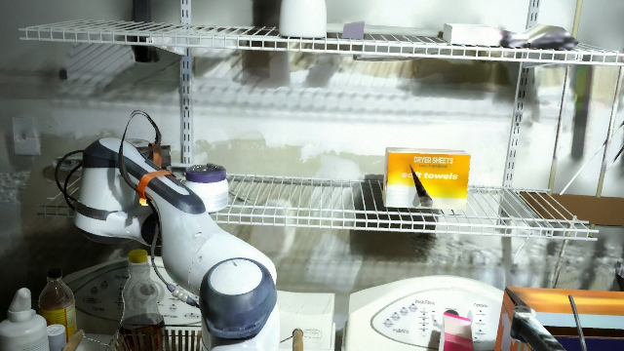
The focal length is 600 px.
Along the camera's viewing axis, the orange box at <428, 171> is 1.32 metres out.
The distance between the lens and the yellow capped clear bottle at <140, 310> is 1.26 metres.
From where the picture was taken, the spot at pixel <543, 147> is about 1.59 metres away.
Measured from the camera, the farther of the spot at pixel <534, 187> and the spot at pixel <173, 347> is the spot at pixel <534, 187>.
Of the spot at pixel <141, 335> and the spot at pixel <609, 130>, the one with the larger depth is the spot at pixel <609, 130>.
